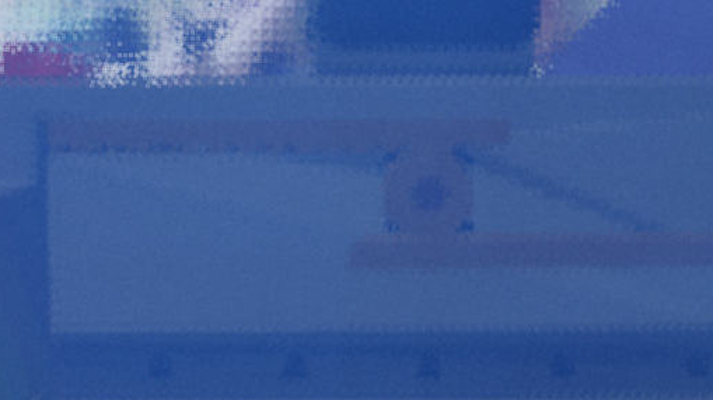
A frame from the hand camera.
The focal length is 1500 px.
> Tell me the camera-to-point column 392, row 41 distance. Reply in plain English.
The camera is 85 mm from point column 392, row 41.
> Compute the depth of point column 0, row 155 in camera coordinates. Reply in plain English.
Roughly 88 mm from the viewpoint.
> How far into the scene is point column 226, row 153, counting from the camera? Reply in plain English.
About 88 mm from the camera.
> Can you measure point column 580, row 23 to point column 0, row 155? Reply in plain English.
Estimated: 34 mm.
